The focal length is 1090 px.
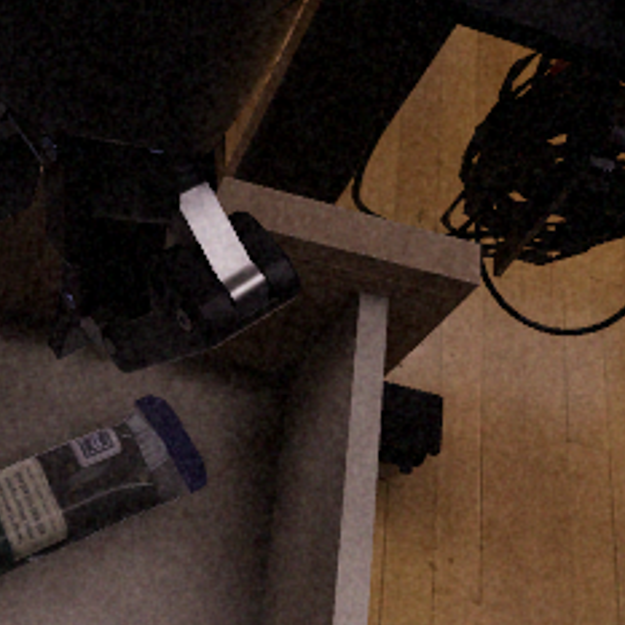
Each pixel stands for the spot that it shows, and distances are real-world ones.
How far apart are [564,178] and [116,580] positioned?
32.9 cm

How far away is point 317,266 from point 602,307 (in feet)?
3.732

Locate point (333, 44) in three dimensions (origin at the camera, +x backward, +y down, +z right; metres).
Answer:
(-0.678, -0.170, 0.014)

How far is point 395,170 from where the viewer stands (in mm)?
1475

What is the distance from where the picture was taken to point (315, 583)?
0.408 meters

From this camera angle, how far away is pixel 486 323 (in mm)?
1419

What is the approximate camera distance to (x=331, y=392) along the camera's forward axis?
44.3 centimetres

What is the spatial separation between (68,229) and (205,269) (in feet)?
0.130

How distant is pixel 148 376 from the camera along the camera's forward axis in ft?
1.620

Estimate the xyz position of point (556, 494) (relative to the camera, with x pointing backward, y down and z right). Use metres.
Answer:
(-1.348, 0.215, 0.292)

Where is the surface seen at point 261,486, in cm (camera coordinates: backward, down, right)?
(-49.0, 7.6, -2.3)

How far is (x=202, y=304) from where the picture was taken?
9.02 inches

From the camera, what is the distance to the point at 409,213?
1.452 meters

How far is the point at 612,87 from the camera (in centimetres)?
57.7

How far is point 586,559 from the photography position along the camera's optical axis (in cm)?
132.5
